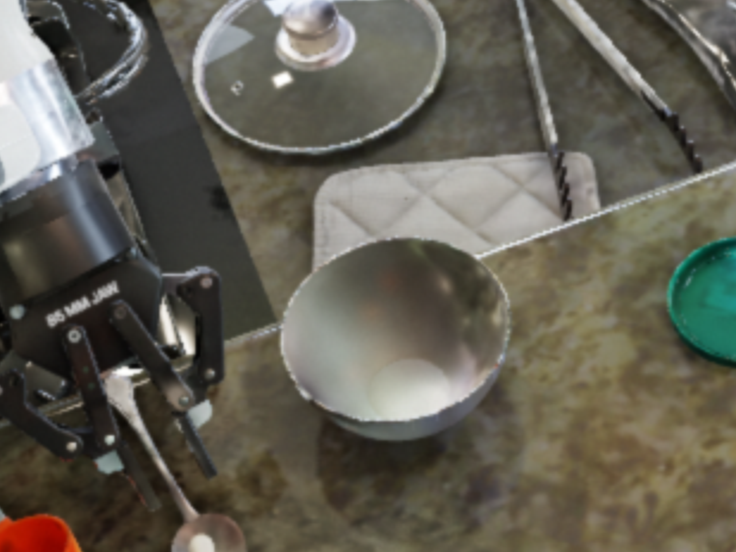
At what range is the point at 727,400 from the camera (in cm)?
103.2

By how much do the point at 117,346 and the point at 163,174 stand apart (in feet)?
1.434

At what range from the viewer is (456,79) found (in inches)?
56.47

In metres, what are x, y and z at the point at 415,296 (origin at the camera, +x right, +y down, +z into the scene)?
(0.027, 0.011, 1.072)

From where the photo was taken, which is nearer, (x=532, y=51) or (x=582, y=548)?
(x=582, y=548)

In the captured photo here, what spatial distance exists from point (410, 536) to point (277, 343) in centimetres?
15.3

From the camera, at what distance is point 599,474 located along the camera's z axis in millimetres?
1015

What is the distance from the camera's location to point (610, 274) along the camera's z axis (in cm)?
109.6

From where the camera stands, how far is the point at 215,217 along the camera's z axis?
54.36 inches

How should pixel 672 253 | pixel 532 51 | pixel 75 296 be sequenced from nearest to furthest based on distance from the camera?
pixel 75 296 → pixel 672 253 → pixel 532 51

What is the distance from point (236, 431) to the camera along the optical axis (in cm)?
106.4

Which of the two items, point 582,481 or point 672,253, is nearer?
point 582,481

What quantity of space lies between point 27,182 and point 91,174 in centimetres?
3.4

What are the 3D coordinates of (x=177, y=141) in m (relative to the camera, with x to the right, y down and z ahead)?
(-0.140, -0.099, 1.432)

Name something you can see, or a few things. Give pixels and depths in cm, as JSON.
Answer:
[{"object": "steel mixing bowl", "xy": [413, 305], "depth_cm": 107.4}, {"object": "glass pan lid", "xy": [306, 44], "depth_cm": 142.0}]

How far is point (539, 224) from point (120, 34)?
1.286 feet

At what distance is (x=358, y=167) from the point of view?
4.576ft

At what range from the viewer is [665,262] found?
1096mm
